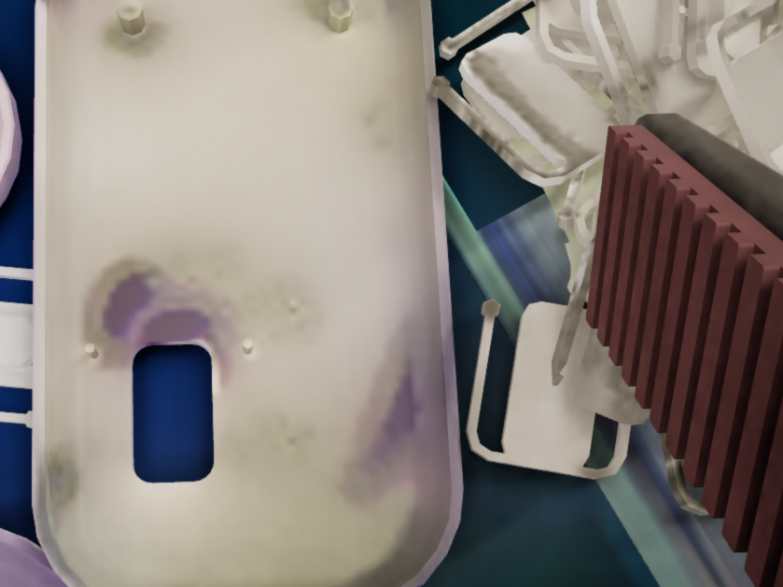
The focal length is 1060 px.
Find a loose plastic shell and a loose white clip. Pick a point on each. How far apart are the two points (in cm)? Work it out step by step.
Loose plastic shell: at (267, 133), depth ≈ 13.2 cm
Loose white clip: at (548, 440), depth ≈ 12.7 cm
Difference in the image plane ≈ 5.1 cm
Depth difference = 13.2 - 12.7 = 0.5 cm
Distance = sqrt(difference in the image plane^2 + depth difference^2) = sqrt(5.1^2 + 0.5^2) = 5.1 cm
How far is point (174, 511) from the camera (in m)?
0.123
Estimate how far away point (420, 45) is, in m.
0.129
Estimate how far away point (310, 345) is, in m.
0.127
